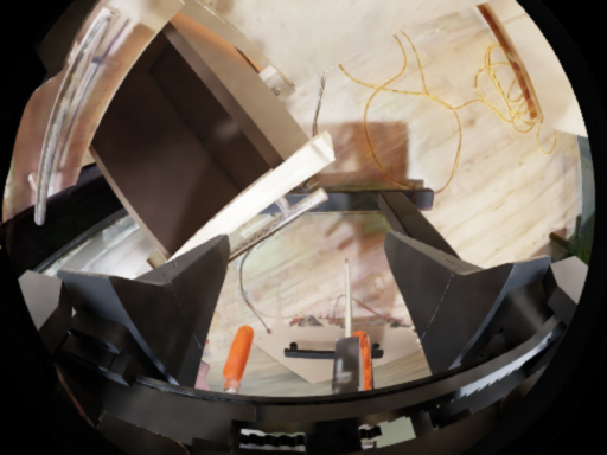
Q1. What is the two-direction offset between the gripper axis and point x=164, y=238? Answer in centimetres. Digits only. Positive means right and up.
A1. -16.1, -5.7

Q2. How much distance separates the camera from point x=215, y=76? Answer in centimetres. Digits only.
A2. 14.4

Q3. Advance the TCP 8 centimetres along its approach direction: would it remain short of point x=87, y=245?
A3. no

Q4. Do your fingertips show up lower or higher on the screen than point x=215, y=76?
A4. lower

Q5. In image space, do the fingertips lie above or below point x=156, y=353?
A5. above

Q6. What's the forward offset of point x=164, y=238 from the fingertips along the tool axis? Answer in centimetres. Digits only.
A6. 11.0

